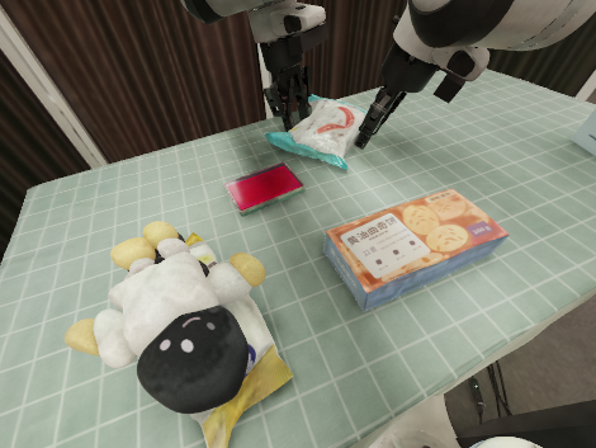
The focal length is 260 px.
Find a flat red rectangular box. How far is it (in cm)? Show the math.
Pixel: (273, 191)
Edges: (232, 200), (295, 175)
Apparent span = √((295 − 232)² + (200 − 175)²) = 68 px
True span ≈ 12.1 cm
Depth = focal length × true span / apparent span = 260 × 12.1 / 68 = 46.3 cm
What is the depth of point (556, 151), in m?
0.487
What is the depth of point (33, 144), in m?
0.659
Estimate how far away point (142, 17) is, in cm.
59.6
